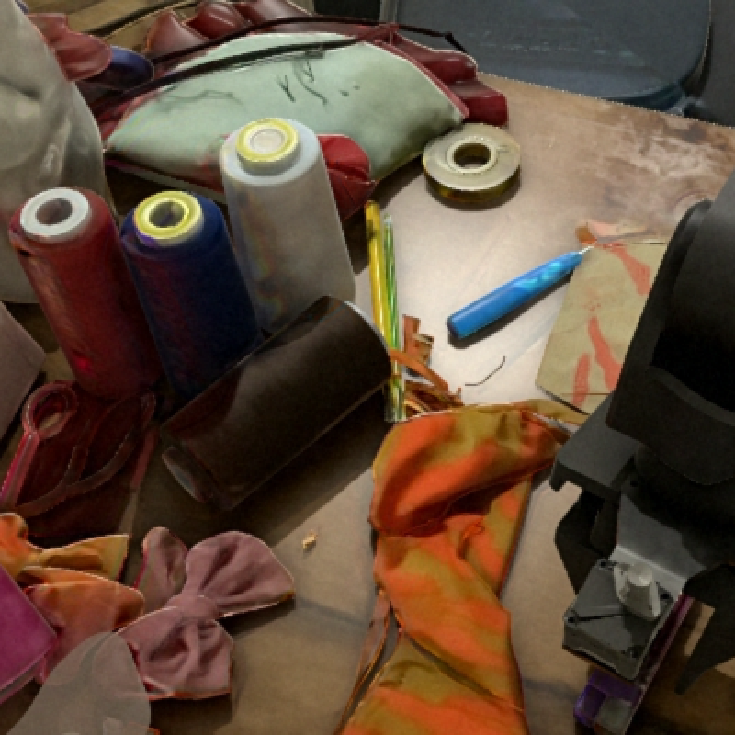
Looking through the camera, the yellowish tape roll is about 66.2 centimeters away.
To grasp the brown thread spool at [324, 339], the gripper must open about 5.0 centimeters.
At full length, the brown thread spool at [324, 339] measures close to 11.7 centimeters.
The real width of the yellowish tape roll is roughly 5.8 centimeters.
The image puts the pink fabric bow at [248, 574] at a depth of 49.4 centimeters.
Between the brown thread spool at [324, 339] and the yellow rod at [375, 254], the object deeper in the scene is the yellow rod.
